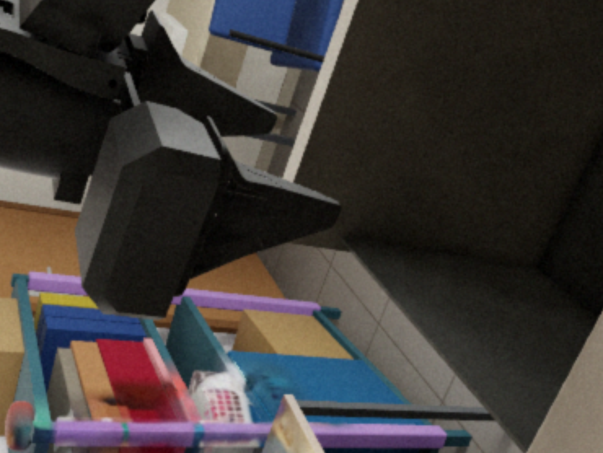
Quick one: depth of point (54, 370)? about 204.6 cm
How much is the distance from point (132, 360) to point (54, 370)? about 21.4 cm
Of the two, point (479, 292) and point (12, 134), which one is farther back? point (479, 292)
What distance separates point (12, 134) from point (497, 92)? about 44.5 cm
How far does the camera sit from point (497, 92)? about 60.2 cm
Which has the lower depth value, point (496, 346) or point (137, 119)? point (137, 119)
